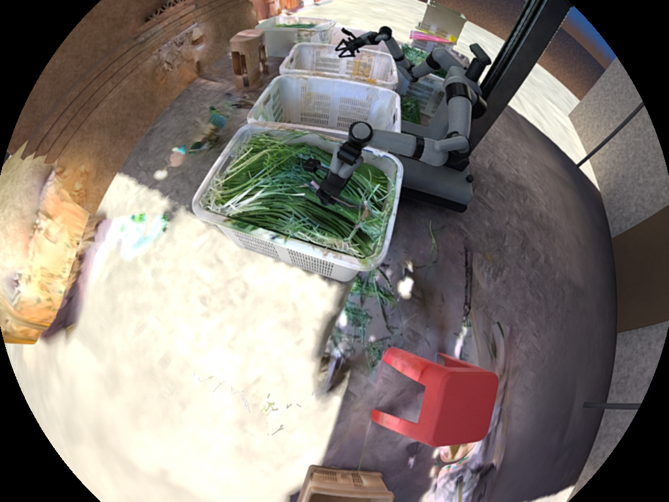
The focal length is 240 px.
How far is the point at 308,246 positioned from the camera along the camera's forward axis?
2.255ft

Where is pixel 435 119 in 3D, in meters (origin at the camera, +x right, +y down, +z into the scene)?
(0.478, -0.624, 0.930)

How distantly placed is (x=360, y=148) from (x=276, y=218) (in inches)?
13.91

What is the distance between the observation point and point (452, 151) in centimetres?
55.4

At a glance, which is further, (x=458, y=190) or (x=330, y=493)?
(x=458, y=190)

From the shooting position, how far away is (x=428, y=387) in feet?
1.87

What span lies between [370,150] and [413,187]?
0.34 m

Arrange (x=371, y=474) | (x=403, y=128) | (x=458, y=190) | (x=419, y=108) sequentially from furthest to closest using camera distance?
(x=419, y=108) → (x=403, y=128) → (x=458, y=190) → (x=371, y=474)

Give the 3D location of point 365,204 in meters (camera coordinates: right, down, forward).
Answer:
(0.104, -0.154, 0.777)

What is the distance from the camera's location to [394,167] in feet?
2.68

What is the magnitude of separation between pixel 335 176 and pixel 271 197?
257mm

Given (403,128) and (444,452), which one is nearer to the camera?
(444,452)

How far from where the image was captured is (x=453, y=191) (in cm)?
104.0

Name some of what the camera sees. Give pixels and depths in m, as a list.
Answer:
- red plastic stool (461, 415): 0.484 m
- white plastic basket (287, 111): 1.248 m
- brown stool (252, 43): 1.088 m
- white plastic crate (345, 270): 0.848 m

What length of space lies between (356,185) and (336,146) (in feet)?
0.82

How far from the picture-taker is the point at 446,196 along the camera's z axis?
106.8cm

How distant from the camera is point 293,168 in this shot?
75.8 centimetres

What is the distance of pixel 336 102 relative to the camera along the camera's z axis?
117.0 centimetres
